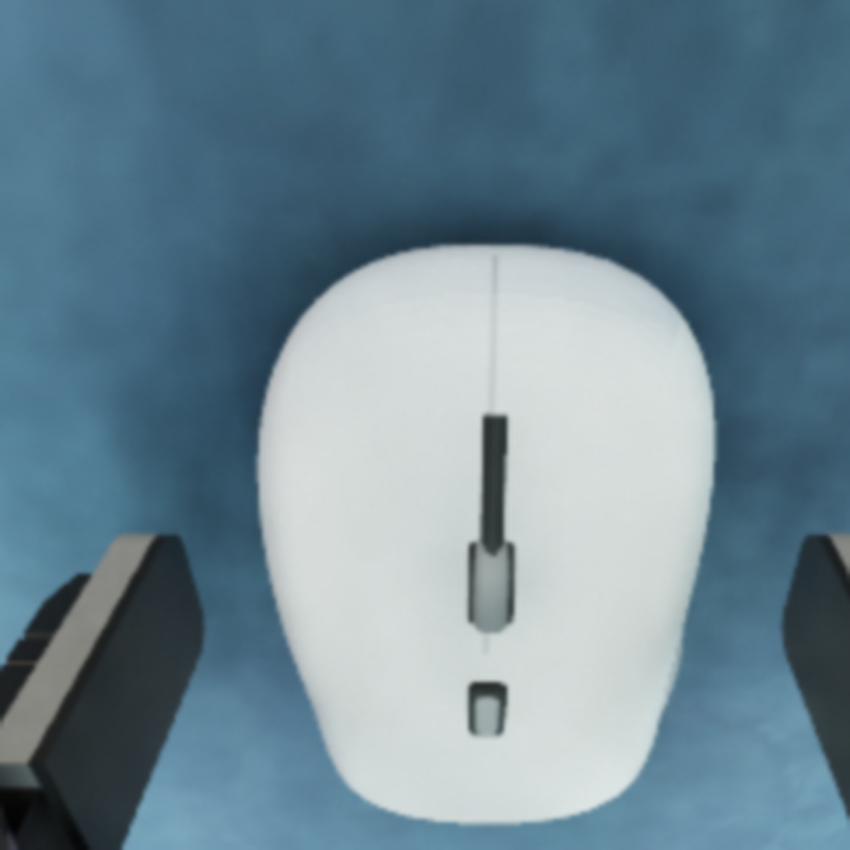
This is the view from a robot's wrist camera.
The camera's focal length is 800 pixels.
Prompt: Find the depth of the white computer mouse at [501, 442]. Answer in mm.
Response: 89 millimeters or so.

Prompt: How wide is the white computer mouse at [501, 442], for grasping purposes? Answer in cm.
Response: It's about 5.4 centimeters across.

